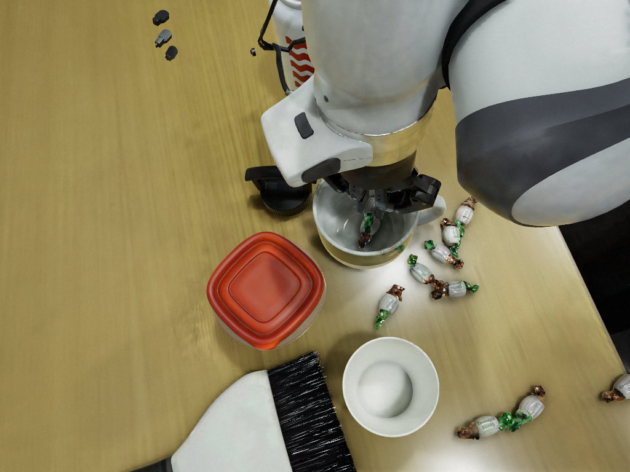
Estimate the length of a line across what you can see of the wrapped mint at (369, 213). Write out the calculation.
Actual size ≈ 4.8 cm
Edges: (368, 235), (370, 195)
Size in pixels = √((370 - 368)² + (235 - 195)²) = 40 px
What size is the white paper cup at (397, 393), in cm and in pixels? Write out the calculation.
Actual size ≈ 8.8 cm
Edges: (355, 351), (426, 422)
Size in pixels = √((426 - 355)² + (422 - 351)²) = 100 px
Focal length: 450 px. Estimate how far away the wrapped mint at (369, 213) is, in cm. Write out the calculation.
Depth = focal length × actual size / size in pixels = 450 × 4.8 / 40 = 54.0 cm
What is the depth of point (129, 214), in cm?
63.4
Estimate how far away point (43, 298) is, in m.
0.601
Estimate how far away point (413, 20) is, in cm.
22.2
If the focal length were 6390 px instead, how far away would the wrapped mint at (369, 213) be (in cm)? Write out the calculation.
Depth = focal length × actual size / size in pixels = 6390 × 4.8 / 40 = 766.8 cm
